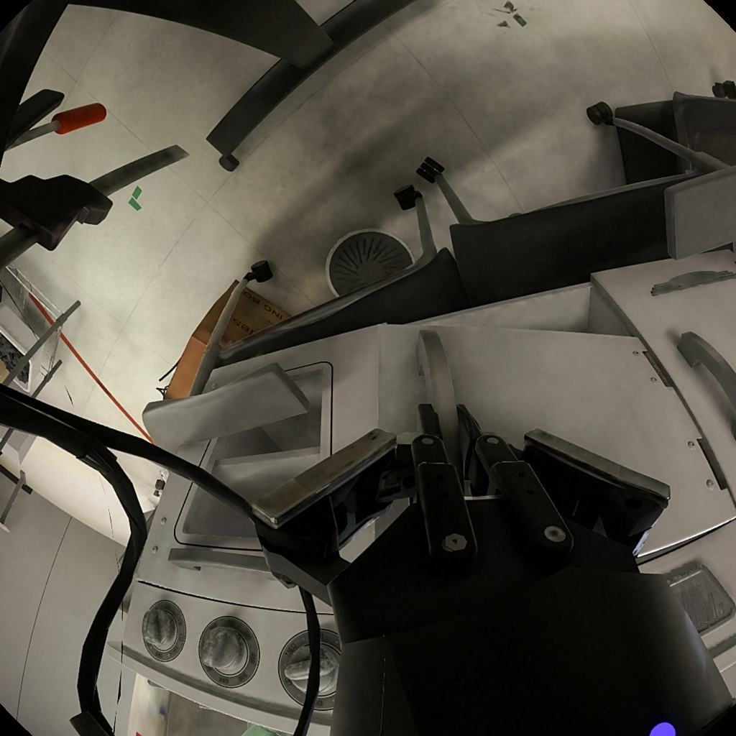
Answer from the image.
Need depth of the oven knob at (215, 650) from the camera.
~16.2 centimeters

Any idea how far the spot at pixel (159, 627) is from the oven knob at (215, 650)?
~7.1 centimeters

Say which is nearer to the lens: the spot at pixel (466, 350) or the spot at pixel (226, 152).
The spot at pixel (466, 350)

Estimate depth: the spot at pixel (290, 29).
~28.6 centimeters

Tell me if the spot at pixel (190, 568) is nearer to the camera than 14 centimeters. True or false?
False

Work out how far the spot at pixel (159, 627) is from the camera's viewpoint.
~18.5 centimeters

Between the spot at pixel (172, 423) and the spot at pixel (371, 325), which is at greater depth?
The spot at pixel (371, 325)

What is the direct line distance between the spot at pixel (466, 350) and the spot at pixel (190, 568)?
~28.3 centimeters

